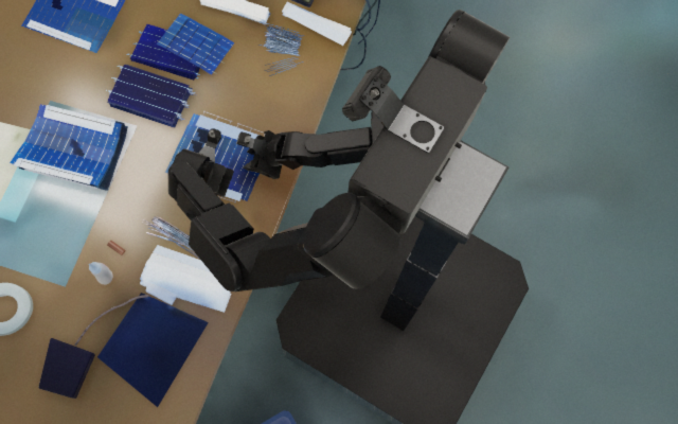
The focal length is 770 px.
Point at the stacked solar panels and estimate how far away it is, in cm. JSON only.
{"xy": [65, 149], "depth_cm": 189.1}
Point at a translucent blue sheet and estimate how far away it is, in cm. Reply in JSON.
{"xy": [42, 228], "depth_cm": 184.8}
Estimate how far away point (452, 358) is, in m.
2.285
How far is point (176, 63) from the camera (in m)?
1.982
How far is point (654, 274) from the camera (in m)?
2.629
